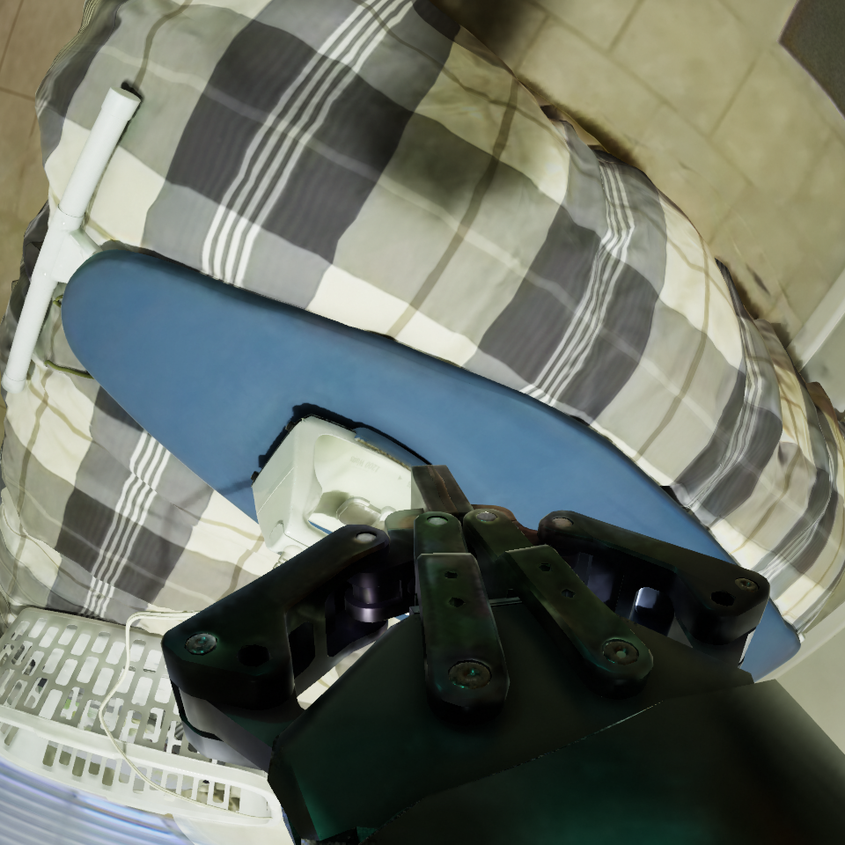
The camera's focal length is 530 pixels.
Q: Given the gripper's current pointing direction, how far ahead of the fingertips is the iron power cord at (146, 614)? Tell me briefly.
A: 20.4 cm ahead.
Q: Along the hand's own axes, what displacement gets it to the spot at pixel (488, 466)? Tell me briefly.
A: Go 12.0 cm right, 10.8 cm down and 29.6 cm forward.
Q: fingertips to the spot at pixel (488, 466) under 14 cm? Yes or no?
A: No
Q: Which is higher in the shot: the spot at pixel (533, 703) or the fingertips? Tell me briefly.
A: The fingertips are higher in the shot.
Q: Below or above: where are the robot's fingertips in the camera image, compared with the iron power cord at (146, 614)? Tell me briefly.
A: The robot's fingertips appear above the iron power cord at (146, 614) in the camera image.
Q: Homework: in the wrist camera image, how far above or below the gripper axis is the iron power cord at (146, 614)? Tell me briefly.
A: Target offset 20.8 cm down.
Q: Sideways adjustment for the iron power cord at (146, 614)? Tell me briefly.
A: Roughly 19.3 cm left.
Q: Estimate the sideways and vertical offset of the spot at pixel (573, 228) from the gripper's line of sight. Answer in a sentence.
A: Move 18.9 cm right and 11.8 cm up to align with the spot at pixel (573, 228).
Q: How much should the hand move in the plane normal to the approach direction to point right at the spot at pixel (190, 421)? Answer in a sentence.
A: It's 16.1 cm left and 6.5 cm down in the gripper's frame.
